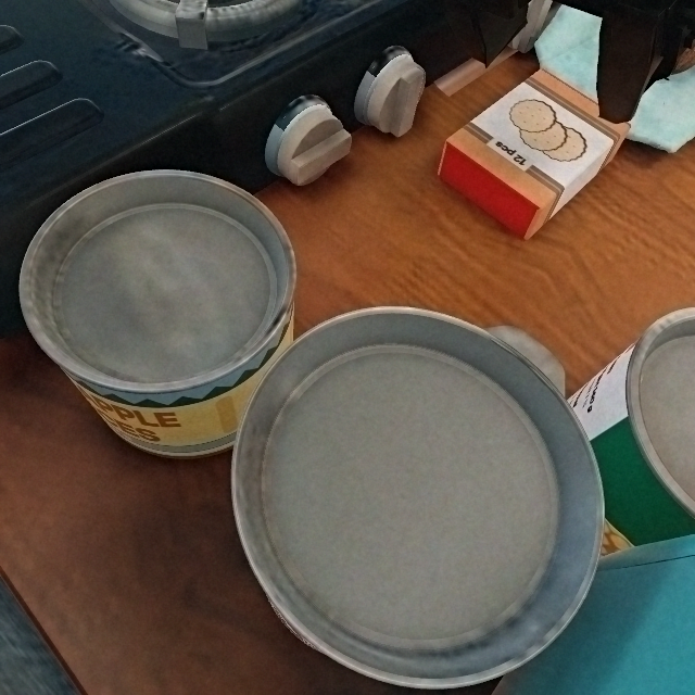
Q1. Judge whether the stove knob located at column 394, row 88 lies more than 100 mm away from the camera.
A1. yes

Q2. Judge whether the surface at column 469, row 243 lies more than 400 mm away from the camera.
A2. no

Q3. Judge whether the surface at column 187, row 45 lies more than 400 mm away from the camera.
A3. no

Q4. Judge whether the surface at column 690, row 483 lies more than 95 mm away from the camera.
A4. yes

